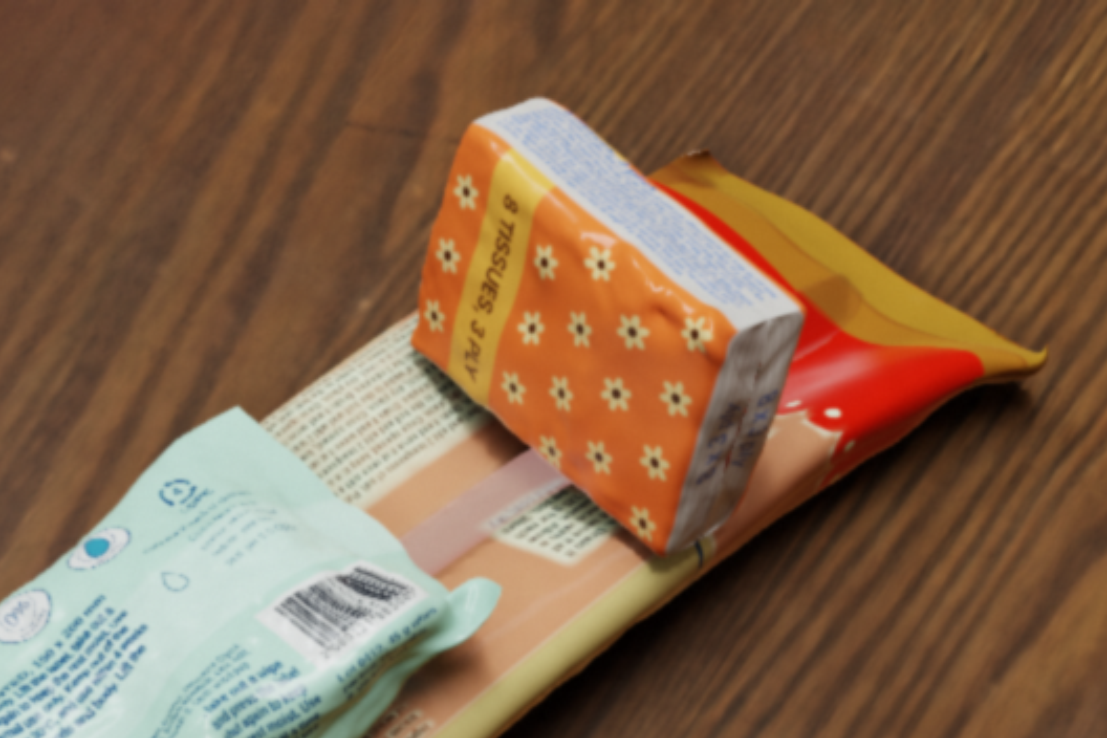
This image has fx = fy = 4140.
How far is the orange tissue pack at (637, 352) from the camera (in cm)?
76.9
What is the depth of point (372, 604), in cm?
70.7
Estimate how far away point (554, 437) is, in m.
0.750
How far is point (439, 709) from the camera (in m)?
0.726
